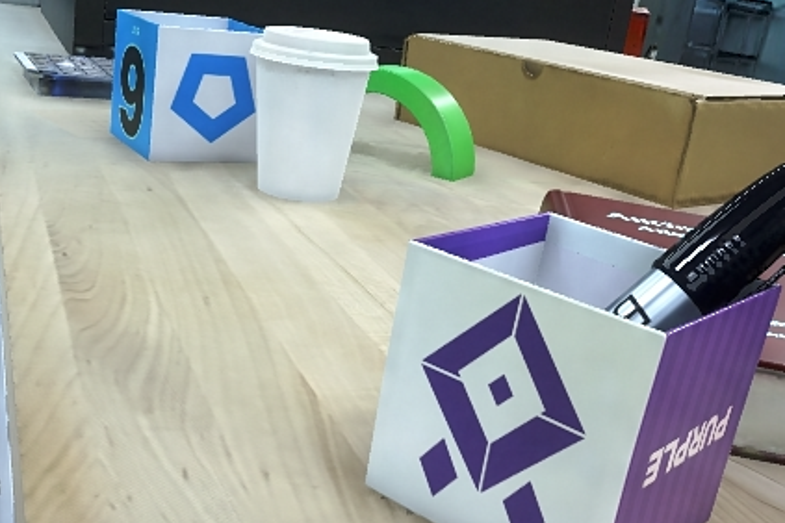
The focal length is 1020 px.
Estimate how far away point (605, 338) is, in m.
0.258
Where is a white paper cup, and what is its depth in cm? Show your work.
Position in the image: (308, 165)
Edge pixels: (295, 199), (313, 67)
Span in the image = √((313 − 295)² + (199 − 67)²) = 133 px
Actual span ≈ 8.6 cm
Distance = focal length × actual span ÷ span in the image = 1020 × 8.6 ÷ 133 = 66.0 cm
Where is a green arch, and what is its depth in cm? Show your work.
Position in the image: (411, 88)
Edge pixels: (385, 64), (473, 175)
Span in the image = √((473 − 385)² + (175 − 64)²) = 142 px
Actual span ≈ 11.0 cm
Distance = focal length × actual span ÷ span in the image = 1020 × 11.0 ÷ 142 = 79.0 cm
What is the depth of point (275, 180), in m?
0.656
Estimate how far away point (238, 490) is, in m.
0.313
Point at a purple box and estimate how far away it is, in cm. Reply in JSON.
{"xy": [585, 410], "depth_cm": 26.5}
